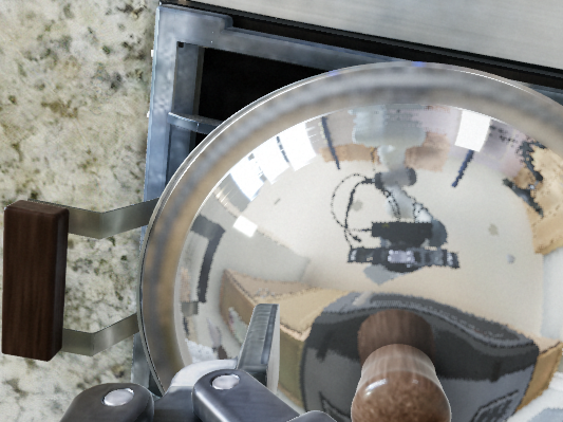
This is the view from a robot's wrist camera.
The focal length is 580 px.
I need to know which of the pan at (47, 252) and the surface at (339, 96) is closer to the gripper fingertips.
=> the surface at (339, 96)
My fingers vs the surface at (481, 118): how far apart, left to right?
=> right by 1.6 inches
does the gripper need to shift right to line up with the surface at (208, 323)
Write 1 for yes and 0 for no.
=> 0
For the surface at (208, 323), give the up-or-down offset from the gripper's boresight in the wrist image.
=> down by 2.1 inches
